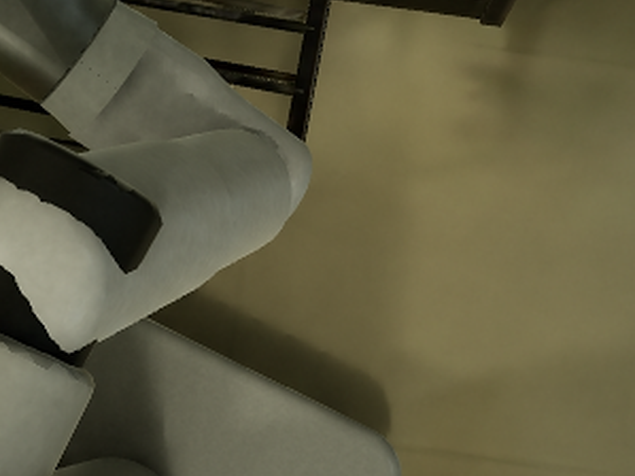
Tell me how far into the scene the black metal rack seen at (315, 41) sits, measured from the camera. A rough figure will do. Don't use digits. -> One hundred thirty-two centimetres
Find the distance between the spot at (230, 41) and the camera. A rough figure will do. Don't use digits. -> One hundred seventy-one centimetres
How far away does the spot at (30, 311) sit from the point where this was shot? A rough figure will do. Don't use digits. -> Forty-eight centimetres
i need the depth for the spot at (631, 139)
A rough figure will do. Don't use digits. -> One hundred seventy-one centimetres
which one is more distant the spot at (336, 417) or the spot at (631, 436) -> The spot at (631, 436)
How far are the black metal rack seen at (315, 41) and the spot at (631, 436) from each other? A rough figure will do. Don't use digits. -> Seventy-five centimetres
